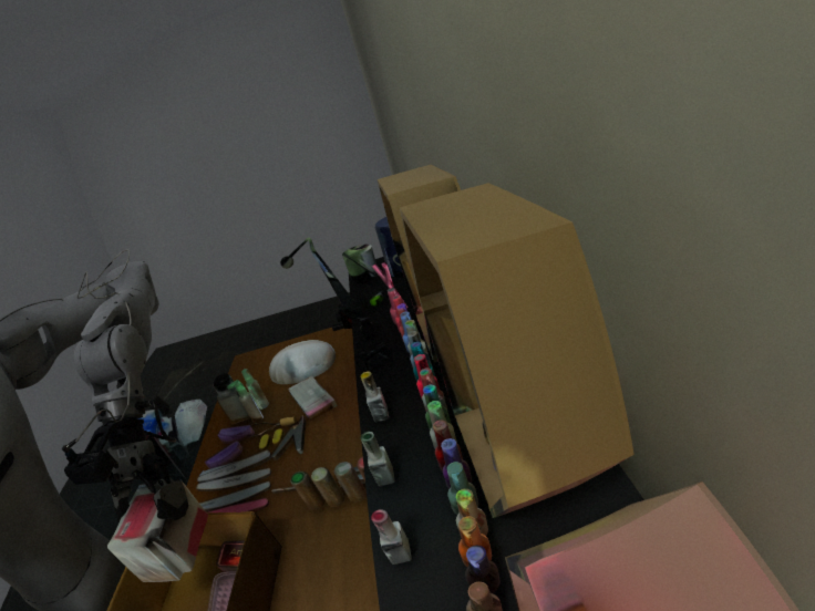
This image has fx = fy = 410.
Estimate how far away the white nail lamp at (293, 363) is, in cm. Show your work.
Physical size ≈ 19.0 cm
Endpoints: (269, 372), (334, 350)
Apparent size = √((334 − 269)² + (372 − 350)²) = 69 px
Distance = focal length × physical size / apparent size = 410 × 19.0 / 69 = 112.9 cm
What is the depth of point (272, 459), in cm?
78.8
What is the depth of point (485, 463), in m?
0.441
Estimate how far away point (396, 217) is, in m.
0.545
